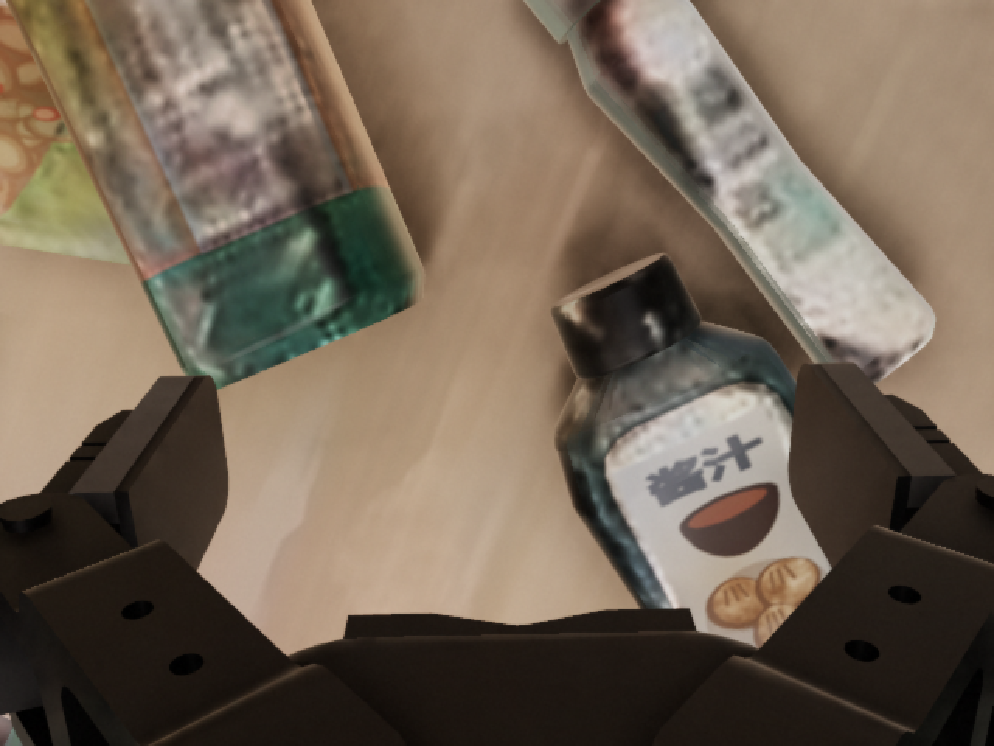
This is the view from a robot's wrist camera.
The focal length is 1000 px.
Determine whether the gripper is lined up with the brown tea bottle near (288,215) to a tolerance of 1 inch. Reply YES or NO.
NO.

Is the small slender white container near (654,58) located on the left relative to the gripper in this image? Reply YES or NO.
NO.

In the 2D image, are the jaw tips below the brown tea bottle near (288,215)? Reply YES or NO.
YES.

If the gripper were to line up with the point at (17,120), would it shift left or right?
From what I can see, left.

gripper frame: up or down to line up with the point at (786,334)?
Move down.

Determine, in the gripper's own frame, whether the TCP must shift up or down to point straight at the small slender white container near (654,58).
Go up.

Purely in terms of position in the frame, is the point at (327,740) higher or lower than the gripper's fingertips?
The point at (327,740) is lower in the frame.

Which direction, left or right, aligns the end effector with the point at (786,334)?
Right, no doubt.

